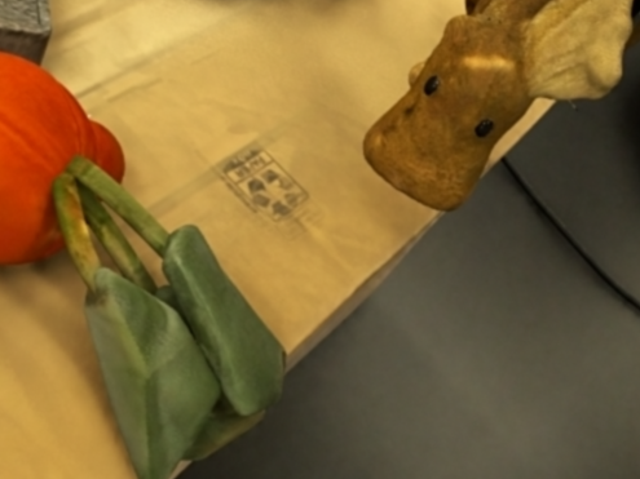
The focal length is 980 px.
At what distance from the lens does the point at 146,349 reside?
35.3 cm

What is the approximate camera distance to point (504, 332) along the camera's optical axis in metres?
0.853

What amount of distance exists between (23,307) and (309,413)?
0.374 metres

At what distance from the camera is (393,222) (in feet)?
1.612

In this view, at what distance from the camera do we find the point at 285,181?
1.555ft

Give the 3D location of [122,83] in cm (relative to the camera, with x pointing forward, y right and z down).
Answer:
(46.2, -9.1, -7.1)

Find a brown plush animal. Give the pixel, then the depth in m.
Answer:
(581, 5), 0.377 m

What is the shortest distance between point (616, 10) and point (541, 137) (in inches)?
25.99

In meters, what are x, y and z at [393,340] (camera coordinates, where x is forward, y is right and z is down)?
(0.795, 0.061, 0.083)

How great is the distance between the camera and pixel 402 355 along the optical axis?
2.593 ft

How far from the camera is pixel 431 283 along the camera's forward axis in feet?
2.775

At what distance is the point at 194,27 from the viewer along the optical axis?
50.1 centimetres

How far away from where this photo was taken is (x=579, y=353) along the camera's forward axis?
2.888 feet

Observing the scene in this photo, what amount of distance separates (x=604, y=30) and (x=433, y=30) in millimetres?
225

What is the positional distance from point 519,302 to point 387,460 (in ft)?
0.741
